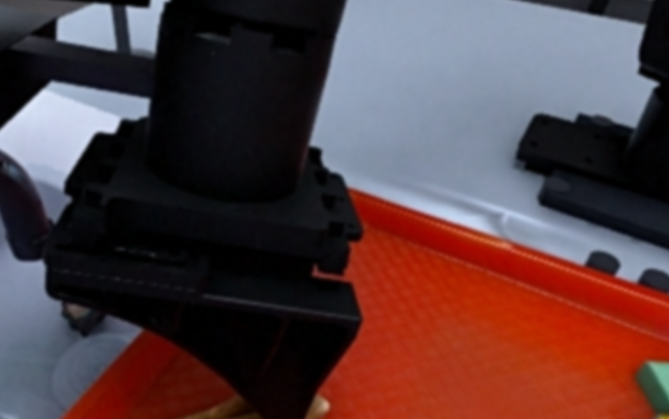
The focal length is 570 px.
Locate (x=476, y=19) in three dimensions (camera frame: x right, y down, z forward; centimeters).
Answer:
(16.6, -23.4, 74.2)

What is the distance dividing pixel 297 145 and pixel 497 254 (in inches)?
8.92

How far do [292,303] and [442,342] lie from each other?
16.9 centimetres

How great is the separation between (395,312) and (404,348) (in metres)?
0.025

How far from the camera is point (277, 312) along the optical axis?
0.179 m

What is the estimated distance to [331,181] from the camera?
0.231 m

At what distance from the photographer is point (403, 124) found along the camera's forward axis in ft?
1.732

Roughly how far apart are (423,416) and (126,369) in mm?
148

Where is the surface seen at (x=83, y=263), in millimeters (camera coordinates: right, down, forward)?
(-75, 16, 160)

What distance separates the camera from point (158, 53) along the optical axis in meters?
0.171

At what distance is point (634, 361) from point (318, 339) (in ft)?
0.693

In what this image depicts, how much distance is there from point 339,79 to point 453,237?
260 mm

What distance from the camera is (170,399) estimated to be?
0.907 ft

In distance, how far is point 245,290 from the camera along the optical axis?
0.592 ft

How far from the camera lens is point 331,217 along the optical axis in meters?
0.190

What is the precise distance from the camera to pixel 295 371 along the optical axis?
217 millimetres

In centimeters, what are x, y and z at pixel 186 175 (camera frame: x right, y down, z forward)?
(-4.8, -1.1, 17.5)

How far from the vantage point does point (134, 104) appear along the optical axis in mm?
508
